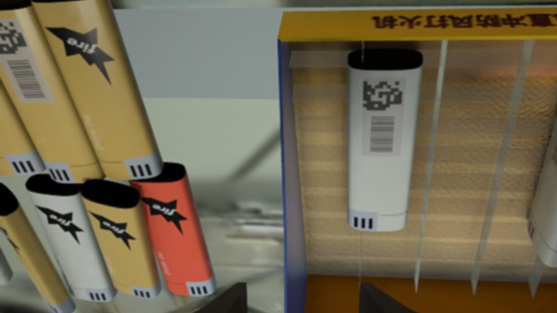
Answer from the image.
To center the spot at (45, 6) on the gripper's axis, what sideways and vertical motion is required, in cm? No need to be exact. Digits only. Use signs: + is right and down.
-8, -8
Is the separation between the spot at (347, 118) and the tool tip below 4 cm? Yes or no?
no
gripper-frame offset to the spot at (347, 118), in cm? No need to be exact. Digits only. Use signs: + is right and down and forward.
2, -4, 6
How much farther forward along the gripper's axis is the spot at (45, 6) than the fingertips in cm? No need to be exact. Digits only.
5
